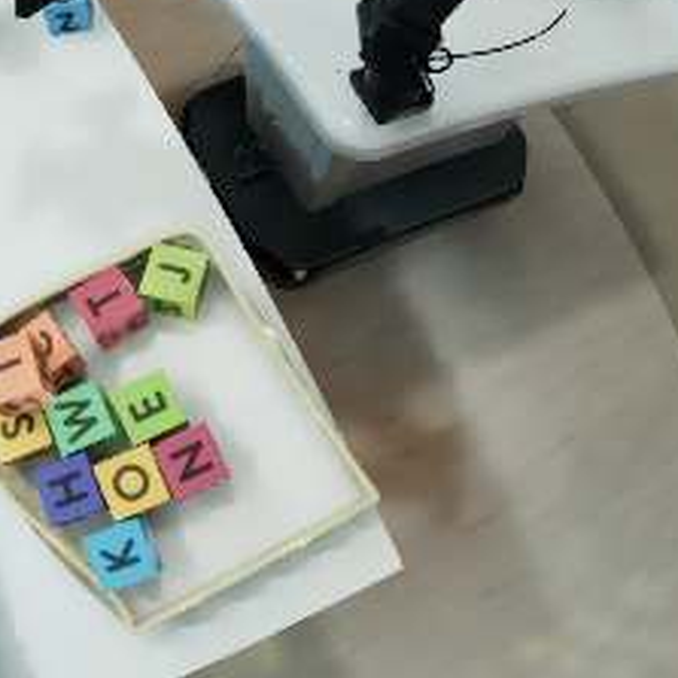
How far from the purple block located at (62, 503) is the pink block located at (180, 457), in millimetres? Answer: 106 mm
Find the depth of the spot at (335, 375). (in millimetres) Answer: 1343 mm
Is the spot at (521, 433) farther from the camera than the purple block located at (62, 503), or is it the other way around? Answer: the spot at (521, 433)
For the spot at (454, 44) and the pink block located at (180, 457), whose distance to the camera is larger? Answer: the spot at (454, 44)
